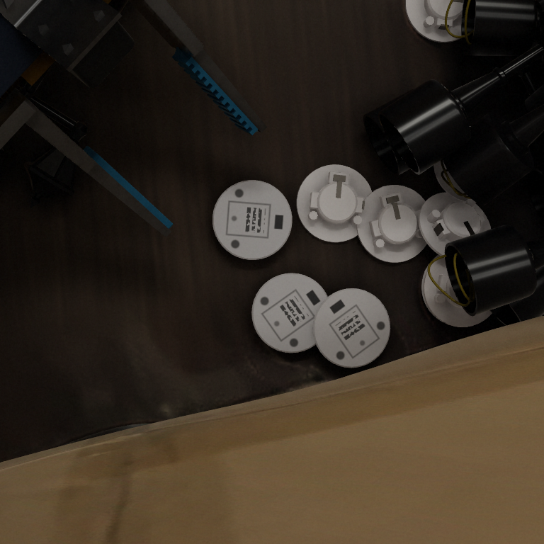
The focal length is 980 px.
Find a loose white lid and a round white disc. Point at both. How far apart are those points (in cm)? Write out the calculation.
Loose white lid: pixel (344, 339), depth ≈ 48.0 cm
Round white disc: pixel (248, 219), depth ≈ 47.8 cm
Difference in the image plane ≈ 7.5 cm
Depth difference = 48.0 - 47.8 = 0.2 cm
Total distance = sqrt(difference in the image plane^2 + depth difference^2) = sqrt(7.5^2 + 0.2^2) = 7.5 cm
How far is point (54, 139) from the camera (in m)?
0.390
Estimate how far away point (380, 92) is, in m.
0.494
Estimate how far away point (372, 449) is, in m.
0.255
